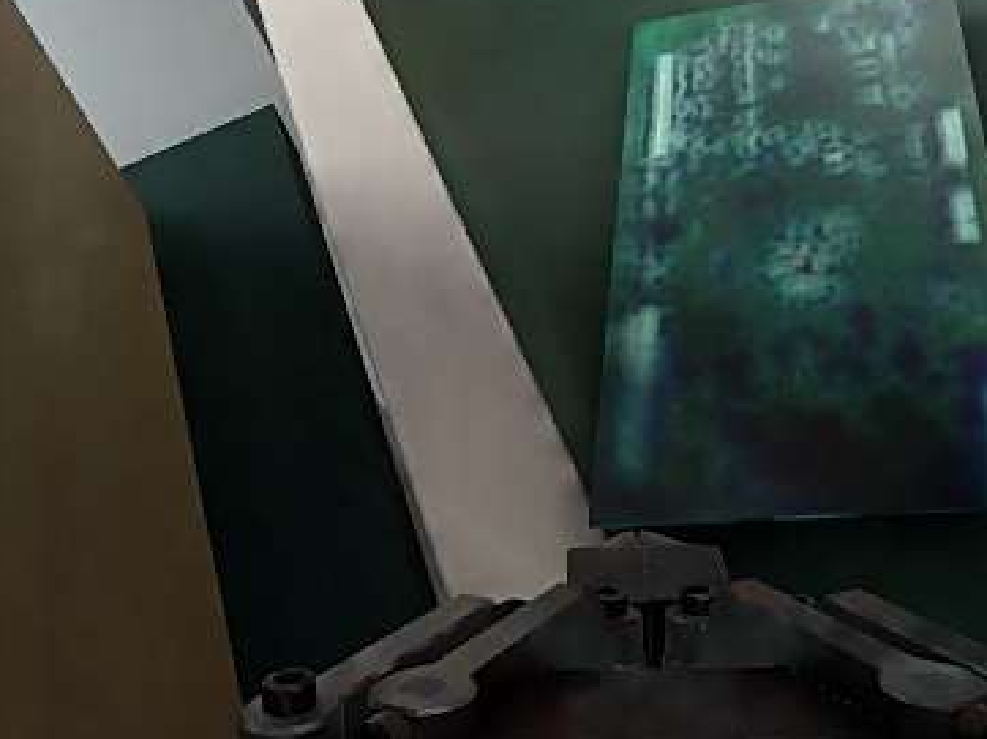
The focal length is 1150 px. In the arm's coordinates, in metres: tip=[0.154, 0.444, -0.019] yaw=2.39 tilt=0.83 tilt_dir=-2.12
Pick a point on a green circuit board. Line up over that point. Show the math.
Green circuit board: at (762, 342)
Where the gripper would land: (663, 621)
Gap right in the image ≈ 0.030 m
Gap up in the image ≈ 0.061 m
Image right, in the arm's axes = (cos(yaw), sin(yaw)) = (cos(2.39), sin(2.39)) = (-0.731, 0.683)
Image up, in the arm's axes = (-sin(yaw), cos(yaw)) = (-0.683, -0.731)
Move = gap right × image right + gap up × image up = 0.030 × (-0.731, 0.683) + 0.061 × (-0.683, -0.731) = (-0.064, -0.024) m
Target = tip + move = (0.154, 0.444) + (-0.064, -0.024) = (0.090, 0.420) m
Distance to move = √((-0.064)² + (-0.024)²) = 0.068 m
Lined up before the move (within 0.02 m)? 0.068 ≥ 0.02, so no
